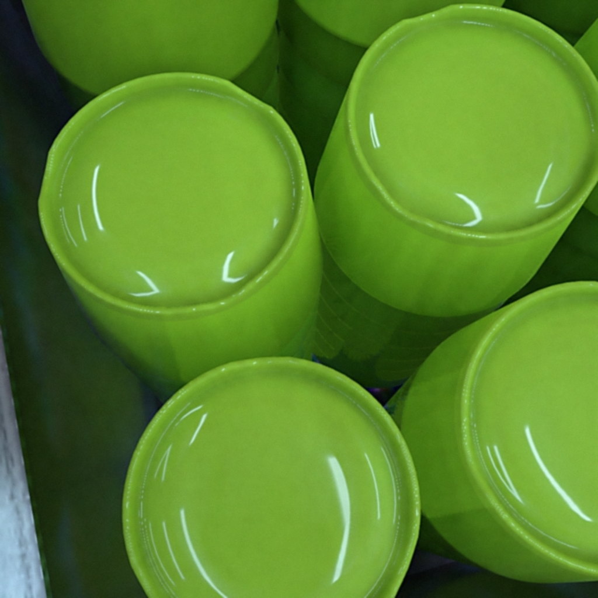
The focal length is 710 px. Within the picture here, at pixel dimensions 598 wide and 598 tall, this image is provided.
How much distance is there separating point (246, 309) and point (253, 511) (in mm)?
67

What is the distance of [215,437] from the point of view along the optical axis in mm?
227

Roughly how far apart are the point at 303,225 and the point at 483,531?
0.392ft

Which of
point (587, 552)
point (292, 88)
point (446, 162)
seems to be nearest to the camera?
point (587, 552)

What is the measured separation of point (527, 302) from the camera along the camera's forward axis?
0.234 m

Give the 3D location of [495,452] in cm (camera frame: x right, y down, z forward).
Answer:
(6.2, 4.9, 22.4)

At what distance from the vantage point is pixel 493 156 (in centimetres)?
24.5

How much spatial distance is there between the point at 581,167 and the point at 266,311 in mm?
123

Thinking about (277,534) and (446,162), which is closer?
(277,534)

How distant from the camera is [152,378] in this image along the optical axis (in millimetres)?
317

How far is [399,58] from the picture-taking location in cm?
25.8

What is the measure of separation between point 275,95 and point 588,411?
0.746 ft

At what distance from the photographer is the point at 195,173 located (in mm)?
247

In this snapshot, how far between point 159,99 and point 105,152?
2.9cm

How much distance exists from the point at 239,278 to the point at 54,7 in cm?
12.2

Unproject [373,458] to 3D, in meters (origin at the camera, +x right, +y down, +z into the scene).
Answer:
(0.024, 0.051, 0.228)

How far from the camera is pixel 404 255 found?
0.260m

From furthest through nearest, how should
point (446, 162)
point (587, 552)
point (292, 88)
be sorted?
1. point (292, 88)
2. point (446, 162)
3. point (587, 552)

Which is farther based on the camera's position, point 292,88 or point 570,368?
point 292,88

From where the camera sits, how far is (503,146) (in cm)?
24.6

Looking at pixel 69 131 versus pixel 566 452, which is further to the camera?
pixel 69 131

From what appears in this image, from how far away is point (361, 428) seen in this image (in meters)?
0.231

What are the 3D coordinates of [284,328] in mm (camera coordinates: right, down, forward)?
(-6, 12, 283)
